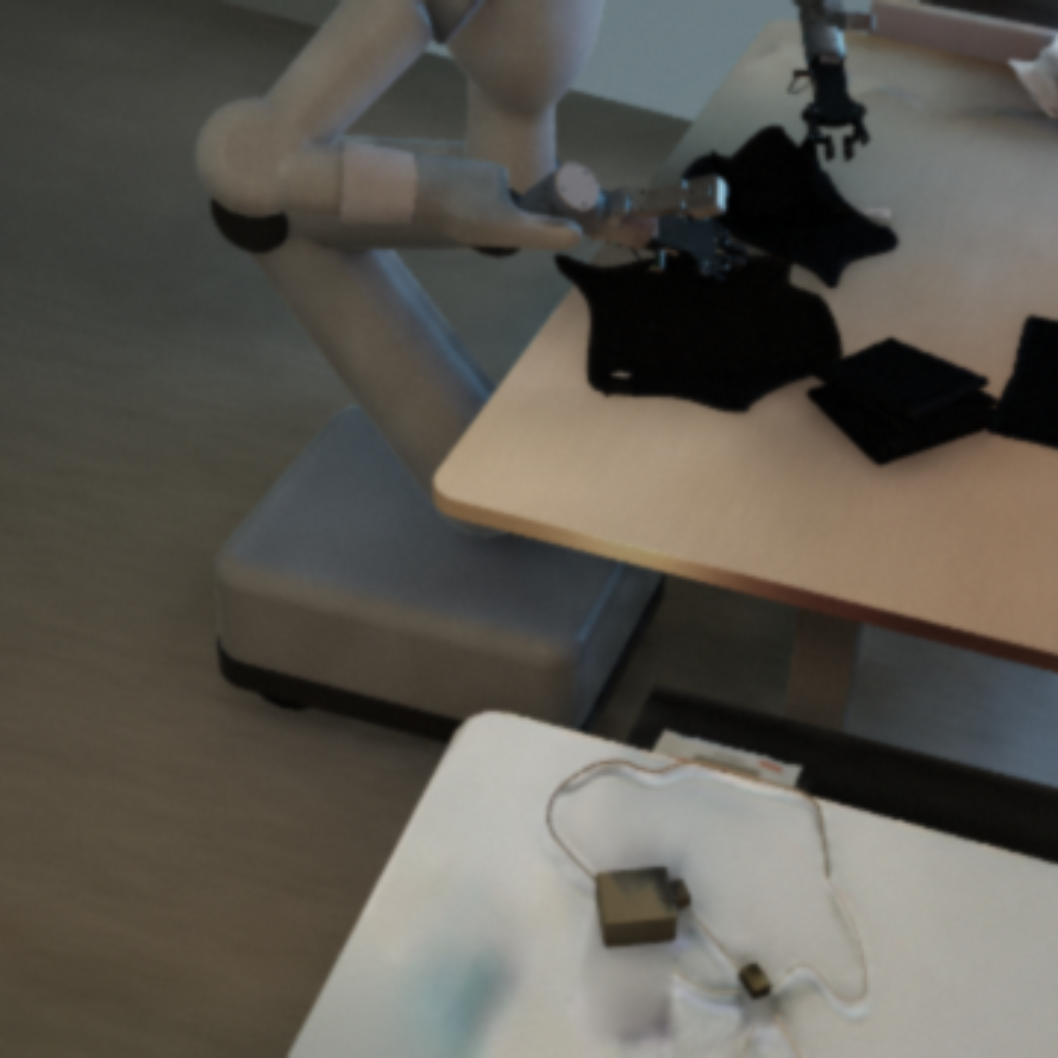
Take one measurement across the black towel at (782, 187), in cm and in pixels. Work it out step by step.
Actual span ≈ 14.8 cm
Edge pixels: (752, 137), (806, 228)
Span in the image = √((806 - 752)² + (228 - 137)²) = 106 px
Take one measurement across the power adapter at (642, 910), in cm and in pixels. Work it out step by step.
Actual span ≈ 6.7 cm
Edge pixels: (639, 870), (646, 942)
Span in the image = √((646 - 639)² + (942 - 870)²) = 72 px
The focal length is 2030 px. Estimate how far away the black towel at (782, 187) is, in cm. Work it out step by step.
Distance = focal length · actual span / span in the image = 2030 · 14.8 / 106 = 283.4 cm
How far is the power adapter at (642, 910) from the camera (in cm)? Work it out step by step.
Distance = focal length · actual span / span in the image = 2030 · 6.7 / 72 = 188.9 cm
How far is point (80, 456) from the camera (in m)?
3.528
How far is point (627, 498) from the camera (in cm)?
237.4
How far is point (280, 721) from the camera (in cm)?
306.6
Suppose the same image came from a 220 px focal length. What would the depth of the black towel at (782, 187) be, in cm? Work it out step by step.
Distance = focal length · actual span / span in the image = 220 · 14.8 / 106 = 30.7 cm
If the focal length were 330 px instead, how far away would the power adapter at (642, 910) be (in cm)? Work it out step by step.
Distance = focal length · actual span / span in the image = 330 · 6.7 / 72 = 30.7 cm
